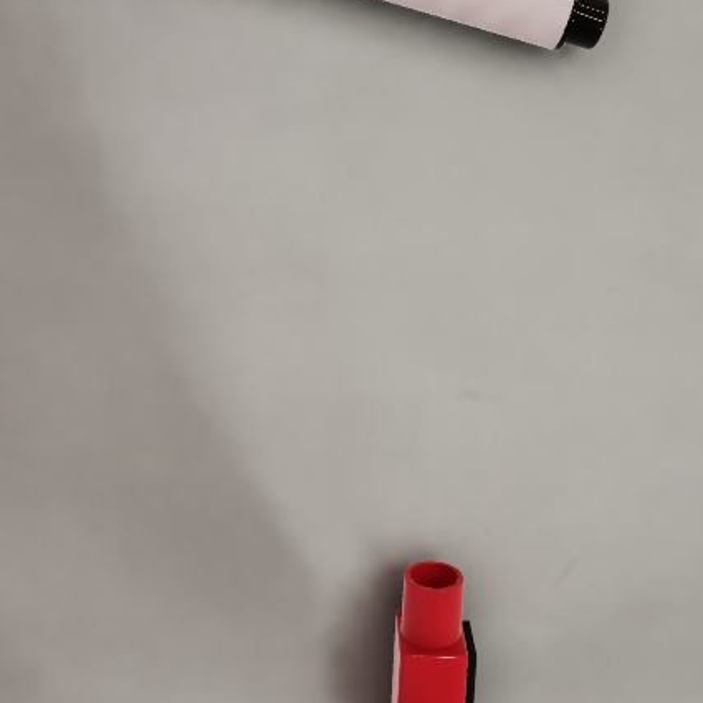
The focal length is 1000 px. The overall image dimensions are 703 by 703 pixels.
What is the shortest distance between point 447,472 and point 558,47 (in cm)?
6.5

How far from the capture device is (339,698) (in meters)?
0.169

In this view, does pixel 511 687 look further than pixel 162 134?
Yes

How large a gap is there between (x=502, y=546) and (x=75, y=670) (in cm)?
7.4

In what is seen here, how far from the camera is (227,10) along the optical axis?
0.136 meters

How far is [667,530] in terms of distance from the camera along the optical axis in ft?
0.524

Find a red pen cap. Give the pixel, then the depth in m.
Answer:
(424, 627), 0.152 m

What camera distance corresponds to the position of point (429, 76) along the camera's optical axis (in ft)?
0.454

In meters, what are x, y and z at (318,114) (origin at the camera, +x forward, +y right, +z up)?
(0.140, -0.005, 0.033)

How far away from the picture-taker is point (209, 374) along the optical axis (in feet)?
0.497

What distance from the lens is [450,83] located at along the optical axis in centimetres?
13.9

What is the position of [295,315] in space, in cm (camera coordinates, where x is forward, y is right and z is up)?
(14.9, -0.8, 0.5)

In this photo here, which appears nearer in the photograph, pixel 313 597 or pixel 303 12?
pixel 303 12

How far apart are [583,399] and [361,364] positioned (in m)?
0.034

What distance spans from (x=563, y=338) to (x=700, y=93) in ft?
0.129

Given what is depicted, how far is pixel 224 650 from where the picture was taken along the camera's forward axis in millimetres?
166

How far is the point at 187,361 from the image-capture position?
151mm
